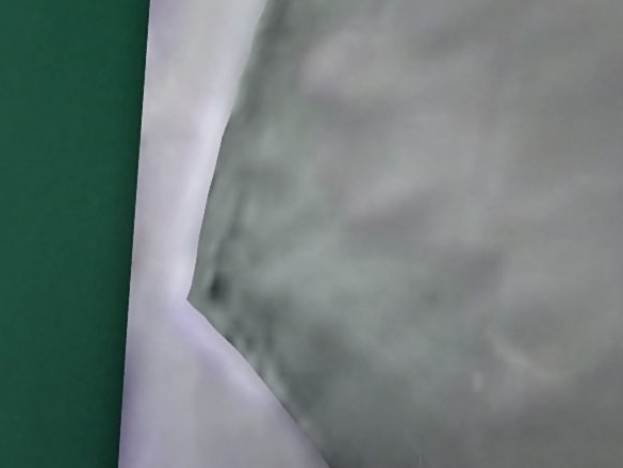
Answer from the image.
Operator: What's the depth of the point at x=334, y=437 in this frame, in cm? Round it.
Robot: 12 cm
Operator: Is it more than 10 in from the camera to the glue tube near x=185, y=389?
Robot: No
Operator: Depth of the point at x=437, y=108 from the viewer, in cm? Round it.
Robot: 12 cm
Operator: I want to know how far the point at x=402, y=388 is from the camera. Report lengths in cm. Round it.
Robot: 11 cm
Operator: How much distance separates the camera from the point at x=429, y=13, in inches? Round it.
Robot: 5 in
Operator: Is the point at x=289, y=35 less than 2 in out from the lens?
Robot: No
